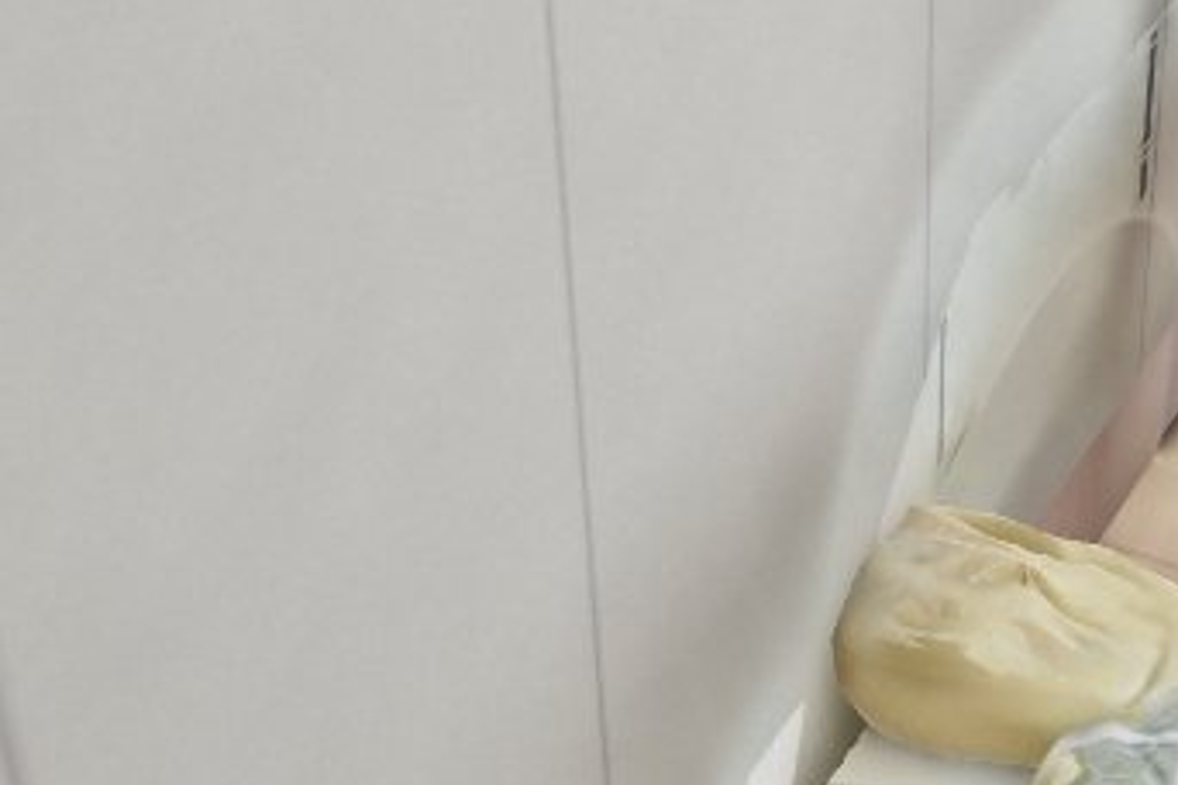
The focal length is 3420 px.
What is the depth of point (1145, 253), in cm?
263.2
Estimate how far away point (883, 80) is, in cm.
202.3
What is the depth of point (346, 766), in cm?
165.8
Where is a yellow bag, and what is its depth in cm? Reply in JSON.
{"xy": [1041, 635], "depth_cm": 220.2}
